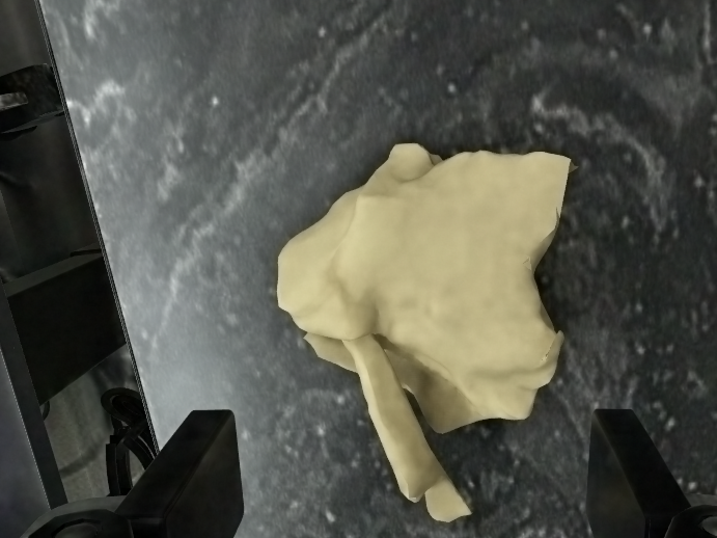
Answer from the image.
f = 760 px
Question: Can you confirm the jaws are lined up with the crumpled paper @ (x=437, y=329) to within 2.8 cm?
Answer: Yes.

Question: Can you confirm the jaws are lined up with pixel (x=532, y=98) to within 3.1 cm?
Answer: No.

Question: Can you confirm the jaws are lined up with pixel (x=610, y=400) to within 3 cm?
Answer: No.

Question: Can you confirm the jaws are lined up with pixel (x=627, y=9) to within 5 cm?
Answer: No.

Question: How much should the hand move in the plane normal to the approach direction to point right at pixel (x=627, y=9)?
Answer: 4.9 cm right and 8.0 cm up.

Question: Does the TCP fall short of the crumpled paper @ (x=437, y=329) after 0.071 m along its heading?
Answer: No.

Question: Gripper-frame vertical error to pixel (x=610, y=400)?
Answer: 2.1 cm down.

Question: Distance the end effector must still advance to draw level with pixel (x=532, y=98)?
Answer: 7.2 cm.

